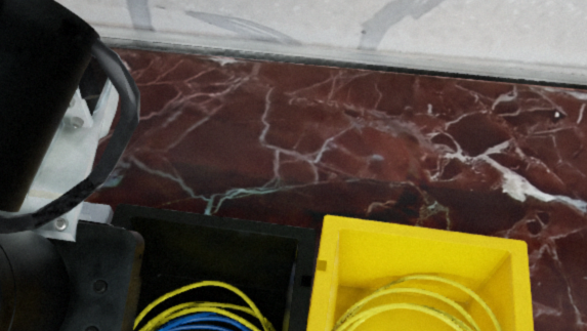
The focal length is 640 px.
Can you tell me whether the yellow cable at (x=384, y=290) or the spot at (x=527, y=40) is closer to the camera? the yellow cable at (x=384, y=290)
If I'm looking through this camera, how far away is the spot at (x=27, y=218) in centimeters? roughly 21.5 cm
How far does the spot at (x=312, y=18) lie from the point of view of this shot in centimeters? roughly 55.5 cm
